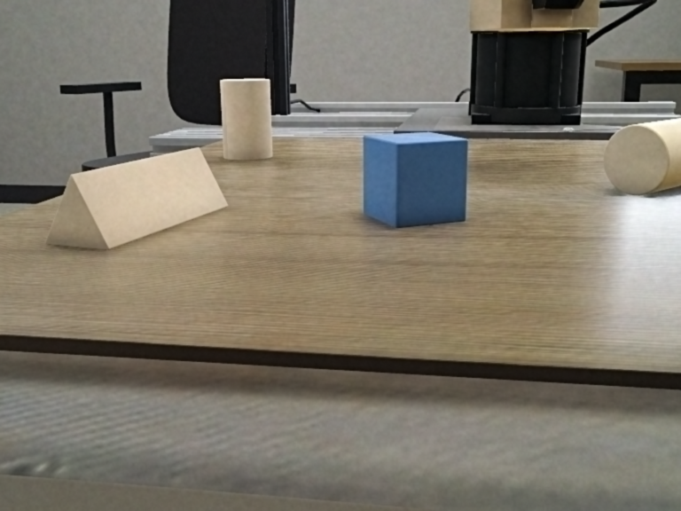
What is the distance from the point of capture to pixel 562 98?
64.0 cm

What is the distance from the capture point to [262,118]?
1.538ft

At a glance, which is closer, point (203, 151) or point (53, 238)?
point (53, 238)

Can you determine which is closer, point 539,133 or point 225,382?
point 225,382

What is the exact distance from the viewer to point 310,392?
15.8 cm

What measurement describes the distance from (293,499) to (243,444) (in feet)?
0.063

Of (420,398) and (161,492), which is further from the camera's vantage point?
(420,398)

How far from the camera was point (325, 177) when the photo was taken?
406mm

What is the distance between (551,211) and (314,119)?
0.562 meters

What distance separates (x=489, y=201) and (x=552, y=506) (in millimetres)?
230

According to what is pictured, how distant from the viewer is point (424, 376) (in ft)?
0.542

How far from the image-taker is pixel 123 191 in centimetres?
27.9

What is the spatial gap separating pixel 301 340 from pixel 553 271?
8.9 cm

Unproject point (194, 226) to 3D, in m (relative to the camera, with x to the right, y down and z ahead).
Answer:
(-0.054, -0.011, 0.296)

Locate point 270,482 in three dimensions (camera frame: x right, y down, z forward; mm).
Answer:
(-11, 36, 125)

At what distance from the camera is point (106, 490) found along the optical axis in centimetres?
12.6

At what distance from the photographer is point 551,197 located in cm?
34.6

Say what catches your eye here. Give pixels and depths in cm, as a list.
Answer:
- blue cube [411, 192]: 28.8 cm
- upright cylinder [245, 129]: 46.6 cm
- cream triangular block [82, 216]: 26.2 cm
